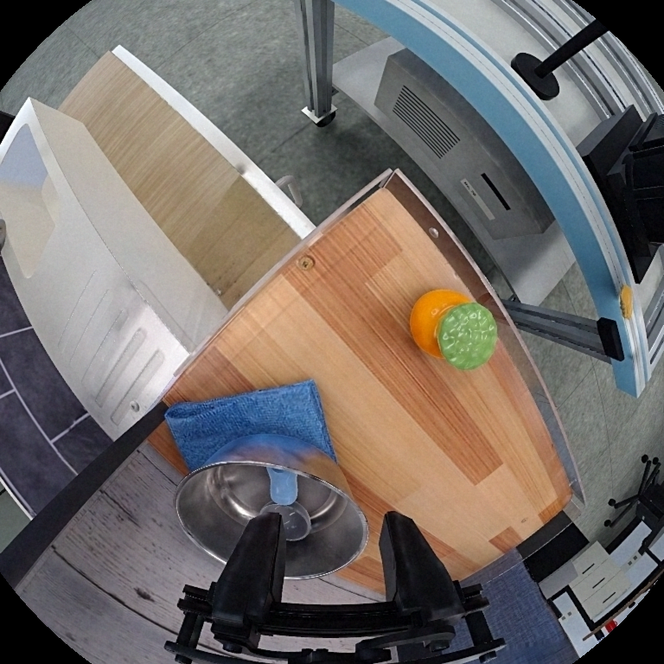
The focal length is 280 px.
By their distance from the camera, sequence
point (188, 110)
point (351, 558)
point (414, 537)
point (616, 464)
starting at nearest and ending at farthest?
point (414, 537) → point (351, 558) → point (188, 110) → point (616, 464)

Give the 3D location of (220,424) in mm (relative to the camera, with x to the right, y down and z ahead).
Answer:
(-72, 59, 164)

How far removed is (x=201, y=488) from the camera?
0.503 ft

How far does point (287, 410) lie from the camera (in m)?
0.163

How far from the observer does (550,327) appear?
0.373 meters

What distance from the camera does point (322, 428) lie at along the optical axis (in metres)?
0.171

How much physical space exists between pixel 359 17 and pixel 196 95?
0.570 m

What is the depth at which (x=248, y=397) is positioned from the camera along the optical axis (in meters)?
0.161

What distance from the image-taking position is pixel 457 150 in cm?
34.7

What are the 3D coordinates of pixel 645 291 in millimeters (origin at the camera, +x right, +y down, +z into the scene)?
(417, -53, 204)

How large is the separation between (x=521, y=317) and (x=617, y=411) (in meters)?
1.107

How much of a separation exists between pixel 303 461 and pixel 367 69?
25.53 inches

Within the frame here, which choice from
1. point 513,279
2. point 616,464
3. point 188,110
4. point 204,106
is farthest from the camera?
point 616,464

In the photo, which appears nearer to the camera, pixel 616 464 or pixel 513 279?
pixel 513 279

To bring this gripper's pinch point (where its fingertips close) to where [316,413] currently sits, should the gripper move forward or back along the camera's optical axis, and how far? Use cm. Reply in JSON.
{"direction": "forward", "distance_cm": 6.7}

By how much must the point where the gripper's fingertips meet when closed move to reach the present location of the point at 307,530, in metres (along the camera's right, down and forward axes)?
(-0.018, 0.053, 0.061)

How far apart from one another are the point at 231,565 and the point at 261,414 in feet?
0.331

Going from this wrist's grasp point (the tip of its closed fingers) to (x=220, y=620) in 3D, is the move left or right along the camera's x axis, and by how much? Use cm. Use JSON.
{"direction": "left", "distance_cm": 3.3}

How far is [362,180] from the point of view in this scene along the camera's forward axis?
2.026 ft

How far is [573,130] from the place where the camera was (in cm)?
16.7

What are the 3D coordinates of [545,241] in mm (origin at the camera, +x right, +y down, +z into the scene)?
(461, -194, 465)

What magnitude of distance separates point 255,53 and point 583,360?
4.830 feet

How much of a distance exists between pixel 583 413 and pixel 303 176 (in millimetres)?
1295

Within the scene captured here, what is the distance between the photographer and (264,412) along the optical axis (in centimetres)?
16.3

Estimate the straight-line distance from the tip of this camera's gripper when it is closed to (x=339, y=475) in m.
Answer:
0.049

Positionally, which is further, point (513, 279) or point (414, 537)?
point (513, 279)

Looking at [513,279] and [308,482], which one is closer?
[308,482]
